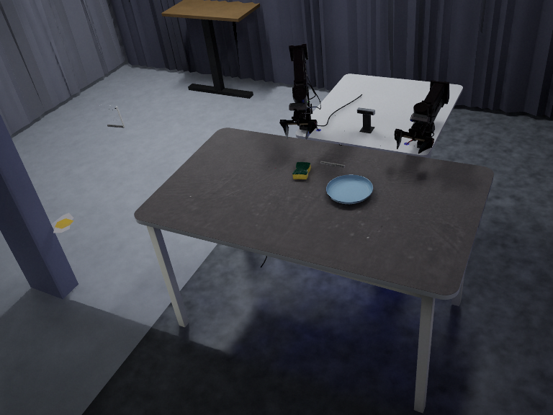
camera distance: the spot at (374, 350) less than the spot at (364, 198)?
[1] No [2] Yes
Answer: [1]
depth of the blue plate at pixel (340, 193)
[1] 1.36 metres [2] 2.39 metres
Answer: [2]
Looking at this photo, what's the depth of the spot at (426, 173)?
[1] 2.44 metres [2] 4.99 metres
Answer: [1]
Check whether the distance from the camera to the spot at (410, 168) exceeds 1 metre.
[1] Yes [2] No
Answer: [1]
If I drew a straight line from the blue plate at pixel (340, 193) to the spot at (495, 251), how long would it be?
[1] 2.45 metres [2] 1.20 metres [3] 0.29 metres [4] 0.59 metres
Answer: [2]
